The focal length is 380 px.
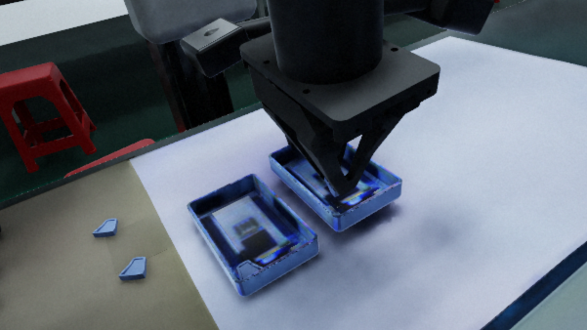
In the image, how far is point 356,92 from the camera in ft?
0.585

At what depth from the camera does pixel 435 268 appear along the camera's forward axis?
0.277 m

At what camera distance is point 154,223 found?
359 mm

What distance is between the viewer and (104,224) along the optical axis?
0.361 m

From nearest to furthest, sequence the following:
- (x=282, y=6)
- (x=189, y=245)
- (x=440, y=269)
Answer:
(x=282, y=6)
(x=440, y=269)
(x=189, y=245)

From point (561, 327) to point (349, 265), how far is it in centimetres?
13.6

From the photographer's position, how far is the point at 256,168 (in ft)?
1.346

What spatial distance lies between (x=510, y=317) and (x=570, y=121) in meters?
0.269

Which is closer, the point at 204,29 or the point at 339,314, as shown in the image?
the point at 339,314

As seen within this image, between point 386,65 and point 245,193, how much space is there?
218 mm

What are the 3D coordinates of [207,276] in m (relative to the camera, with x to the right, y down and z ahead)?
(-0.068, 0.088, 0.298)

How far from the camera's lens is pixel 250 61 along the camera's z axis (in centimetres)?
22.1

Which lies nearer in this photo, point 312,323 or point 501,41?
point 312,323

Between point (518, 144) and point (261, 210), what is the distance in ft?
0.878

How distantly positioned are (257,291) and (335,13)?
203 millimetres

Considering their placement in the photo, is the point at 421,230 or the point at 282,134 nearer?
the point at 421,230

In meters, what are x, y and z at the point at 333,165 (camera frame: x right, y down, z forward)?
(0.023, 0.000, 0.222)

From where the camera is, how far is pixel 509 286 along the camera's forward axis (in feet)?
0.845

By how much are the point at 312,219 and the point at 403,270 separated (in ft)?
0.299

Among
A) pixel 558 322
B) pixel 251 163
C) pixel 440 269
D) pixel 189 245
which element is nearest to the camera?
pixel 558 322

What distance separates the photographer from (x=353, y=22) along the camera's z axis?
0.548ft

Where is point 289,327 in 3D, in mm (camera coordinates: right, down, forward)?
(-3, 109, 254)

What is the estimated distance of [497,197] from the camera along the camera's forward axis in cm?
32.7
